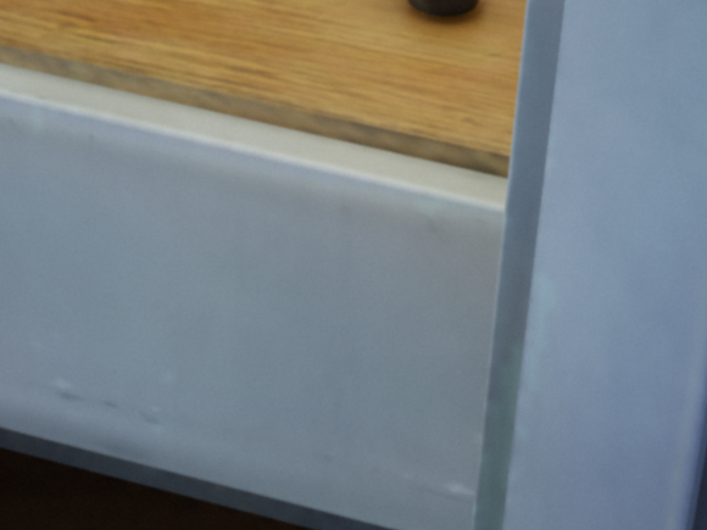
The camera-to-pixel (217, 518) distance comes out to 1.828 m.
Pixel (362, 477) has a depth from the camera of 0.945 m.
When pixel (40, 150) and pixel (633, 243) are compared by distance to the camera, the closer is pixel (633, 243).
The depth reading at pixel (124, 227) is 0.915 m.
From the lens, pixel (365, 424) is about 0.931 m away.
